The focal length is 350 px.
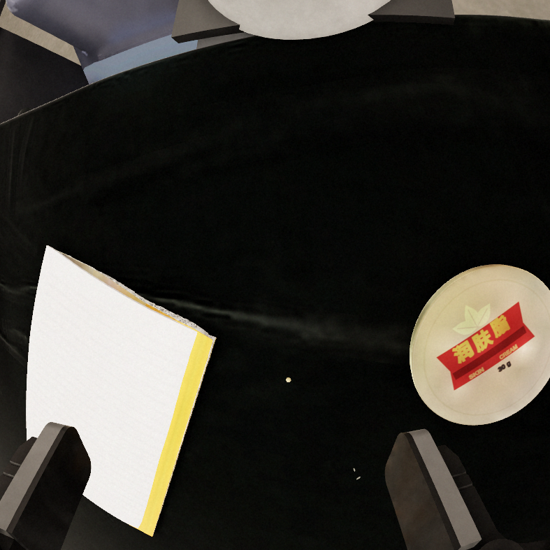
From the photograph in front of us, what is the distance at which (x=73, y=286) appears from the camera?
0.208 meters

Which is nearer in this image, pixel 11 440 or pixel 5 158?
pixel 5 158

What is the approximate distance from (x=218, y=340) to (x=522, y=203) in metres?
0.176

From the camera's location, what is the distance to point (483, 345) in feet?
0.452

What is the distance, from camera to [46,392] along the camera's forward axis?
22.7 cm

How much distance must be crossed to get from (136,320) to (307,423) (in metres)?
0.114

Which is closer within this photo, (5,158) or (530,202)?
(530,202)

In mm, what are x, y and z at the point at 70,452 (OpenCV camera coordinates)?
(-52, 49, 73)

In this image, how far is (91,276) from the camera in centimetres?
20.1

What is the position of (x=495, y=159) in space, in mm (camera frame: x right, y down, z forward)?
(109, -51, 139)

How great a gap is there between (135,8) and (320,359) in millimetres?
396

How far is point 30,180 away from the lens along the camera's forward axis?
0.234m

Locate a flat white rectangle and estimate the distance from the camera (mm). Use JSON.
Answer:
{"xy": [137, 424], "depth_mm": 205}

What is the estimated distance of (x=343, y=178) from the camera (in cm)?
16.2

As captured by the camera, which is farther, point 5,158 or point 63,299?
point 5,158

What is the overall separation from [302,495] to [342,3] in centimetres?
27.7

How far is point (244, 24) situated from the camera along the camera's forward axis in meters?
0.158

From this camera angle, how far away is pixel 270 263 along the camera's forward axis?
0.178 m
